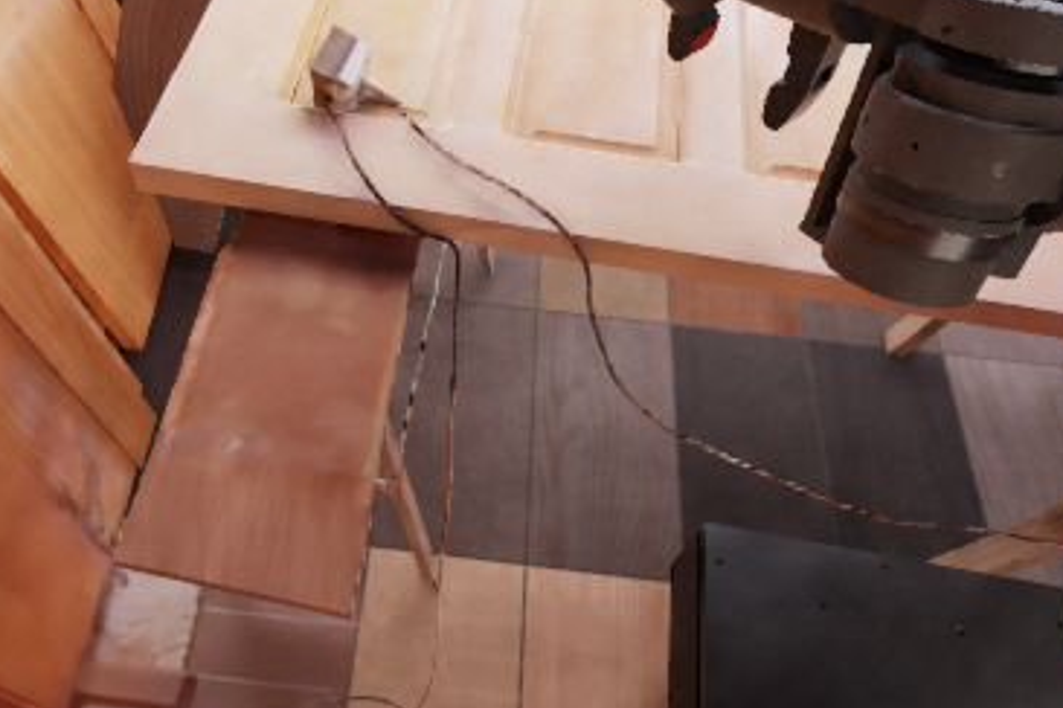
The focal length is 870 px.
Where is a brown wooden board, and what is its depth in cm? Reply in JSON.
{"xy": [297, 497], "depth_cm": 78.8}
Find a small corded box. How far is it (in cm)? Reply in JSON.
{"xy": [341, 88], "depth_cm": 98.7}
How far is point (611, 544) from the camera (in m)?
1.704
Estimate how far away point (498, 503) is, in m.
1.745
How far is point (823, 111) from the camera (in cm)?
104.0
